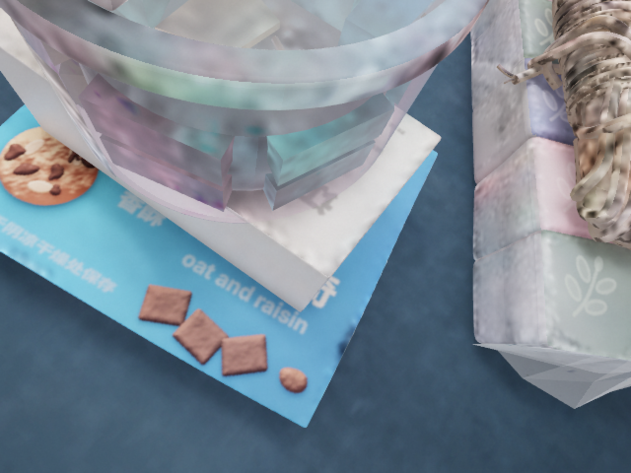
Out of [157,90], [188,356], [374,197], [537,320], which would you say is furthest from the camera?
[537,320]

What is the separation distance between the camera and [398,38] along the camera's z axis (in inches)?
2.64

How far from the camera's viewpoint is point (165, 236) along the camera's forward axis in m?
0.156

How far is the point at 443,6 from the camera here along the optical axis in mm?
72

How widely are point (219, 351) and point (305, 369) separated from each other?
0.032 metres

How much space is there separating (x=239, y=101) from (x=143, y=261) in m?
0.108

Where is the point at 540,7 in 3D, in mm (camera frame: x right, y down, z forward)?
(141, -143, 253)

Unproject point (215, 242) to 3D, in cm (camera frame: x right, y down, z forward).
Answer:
(-3.6, 0.2, 14.7)

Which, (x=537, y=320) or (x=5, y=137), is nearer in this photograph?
(x=5, y=137)

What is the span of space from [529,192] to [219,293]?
0.525 feet

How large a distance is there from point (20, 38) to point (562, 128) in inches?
9.52

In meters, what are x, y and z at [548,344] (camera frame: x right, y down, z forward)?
(0.100, 0.046, 0.173)

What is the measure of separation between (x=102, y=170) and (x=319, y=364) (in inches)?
4.48

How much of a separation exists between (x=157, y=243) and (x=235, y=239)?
4.3cm

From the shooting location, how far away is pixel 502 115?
24.3 cm

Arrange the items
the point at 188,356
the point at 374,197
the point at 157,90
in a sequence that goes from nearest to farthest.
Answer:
the point at 157,90, the point at 374,197, the point at 188,356

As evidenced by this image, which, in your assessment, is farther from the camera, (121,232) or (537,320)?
(537,320)

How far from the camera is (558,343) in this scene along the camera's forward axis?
0.173 m

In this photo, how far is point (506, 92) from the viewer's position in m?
0.243

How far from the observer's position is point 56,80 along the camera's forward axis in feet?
0.253

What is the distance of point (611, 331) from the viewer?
0.589ft

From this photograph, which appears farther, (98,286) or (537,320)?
(537,320)

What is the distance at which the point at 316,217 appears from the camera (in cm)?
11.4
